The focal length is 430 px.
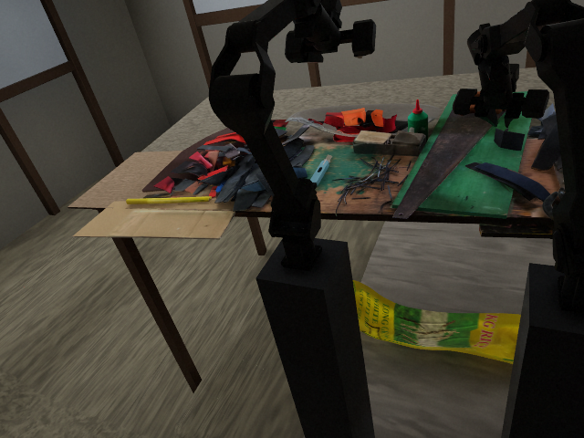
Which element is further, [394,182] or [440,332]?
[440,332]

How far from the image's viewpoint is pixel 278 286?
808 millimetres

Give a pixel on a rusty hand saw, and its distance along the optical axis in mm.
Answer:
(449, 139), 1111 mm

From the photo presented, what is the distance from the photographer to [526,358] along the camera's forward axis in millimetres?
666

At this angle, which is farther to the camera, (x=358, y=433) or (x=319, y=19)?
(x=358, y=433)

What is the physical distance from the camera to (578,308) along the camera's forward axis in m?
0.621

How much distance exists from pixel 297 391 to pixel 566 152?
0.742m

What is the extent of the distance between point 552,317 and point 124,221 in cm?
95.4

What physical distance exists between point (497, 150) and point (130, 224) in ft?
3.028

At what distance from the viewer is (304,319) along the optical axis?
83.8 cm

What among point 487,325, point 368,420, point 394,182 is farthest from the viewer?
point 487,325

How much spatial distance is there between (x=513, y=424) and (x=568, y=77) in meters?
0.589

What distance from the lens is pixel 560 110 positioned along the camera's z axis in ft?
1.978

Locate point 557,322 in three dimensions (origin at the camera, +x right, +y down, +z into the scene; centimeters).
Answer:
(38.1, 14.9, 62.3)

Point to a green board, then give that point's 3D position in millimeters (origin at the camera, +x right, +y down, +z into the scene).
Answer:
(459, 197), at (349, -45, 899)

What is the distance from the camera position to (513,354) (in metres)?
1.370

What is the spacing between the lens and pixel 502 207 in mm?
846

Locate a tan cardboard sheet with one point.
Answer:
[171,221]

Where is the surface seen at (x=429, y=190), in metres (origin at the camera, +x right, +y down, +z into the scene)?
(0.299, -0.063, 0.938)

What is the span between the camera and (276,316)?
0.867 m
